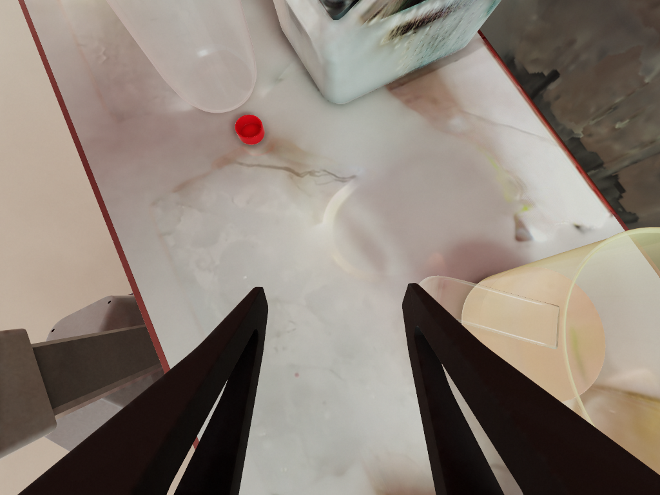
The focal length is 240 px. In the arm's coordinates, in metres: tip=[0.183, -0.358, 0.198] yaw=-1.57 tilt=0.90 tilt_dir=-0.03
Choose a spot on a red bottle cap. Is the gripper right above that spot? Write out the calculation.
Red bottle cap: at (252, 127)
Spot straight below the gripper: (325, 294)
Error right in the image ≈ -0.088 m
Error up in the image ≈ 0.192 m
Image right, in the arm's axes = (cos(yaw), sin(yaw)) = (cos(-1.57), sin(-1.57)) = (0.001, -1.000)
Image up, in the arm's axes = (-sin(yaw), cos(yaw)) = (1.000, 0.001)
Move = error right * image right + error up * image up = -0.088 * (0.001, -1.000) + 0.192 * (1.000, 0.001) = (0.192, 0.088) m
Target = tip + move = (0.183, -0.358) + (0.192, 0.088) = (0.375, -0.270) m
Distance to move = sqrt(0.192^2 + 0.088^2) = 0.211 m
Lined up (within 0.02 m)? 0.211 >= 0.02, so no
